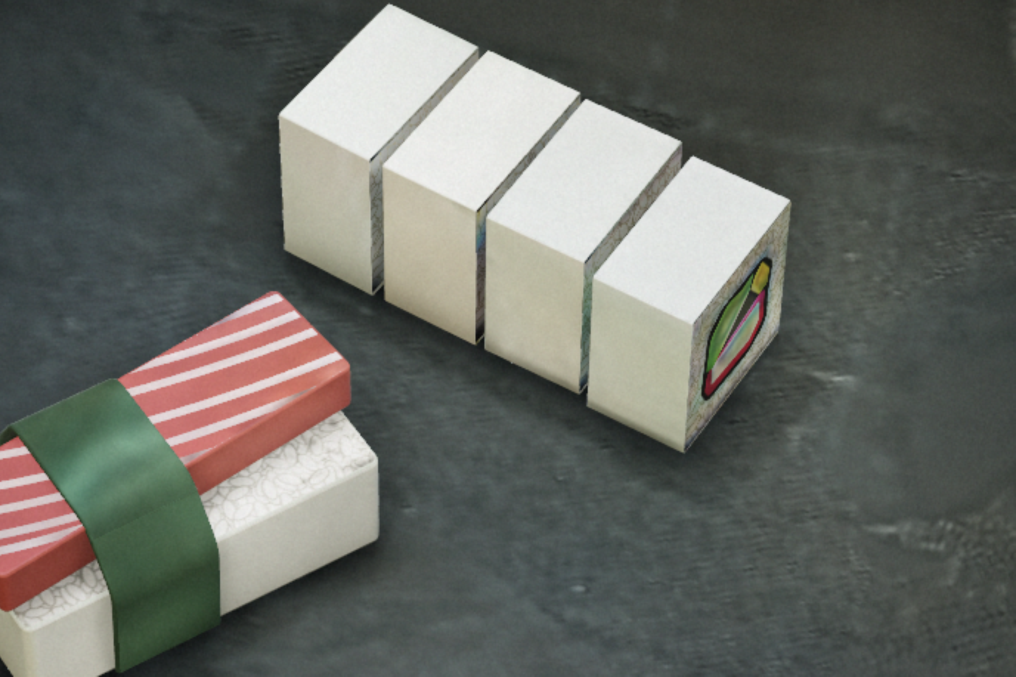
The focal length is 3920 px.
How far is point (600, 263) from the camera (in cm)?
70.3
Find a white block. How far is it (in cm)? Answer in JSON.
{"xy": [724, 281], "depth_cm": 69.3}
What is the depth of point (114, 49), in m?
0.783
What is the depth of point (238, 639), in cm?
68.6
